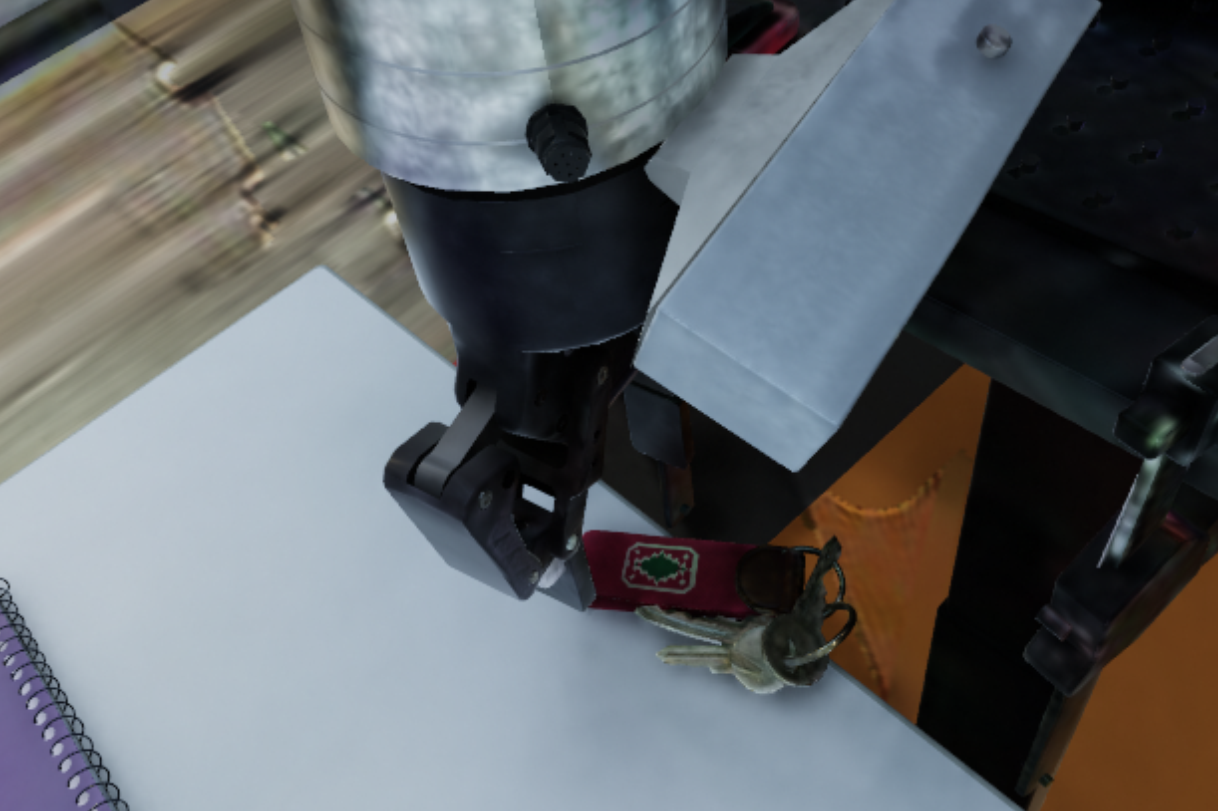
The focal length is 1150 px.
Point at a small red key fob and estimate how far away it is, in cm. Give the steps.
Position in the image: (794, 658)
Edges: (616, 610), (856, 614)
Span in the image = √((856 − 616)² + (614 − 610)²) = 240 px
Actual span ≈ 8.5 cm
Depth = focal length × actual span / span in the image = 1150 × 8.5 / 240 = 40.7 cm
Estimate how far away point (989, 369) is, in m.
0.342
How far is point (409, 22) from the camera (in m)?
0.200
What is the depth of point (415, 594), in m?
0.434
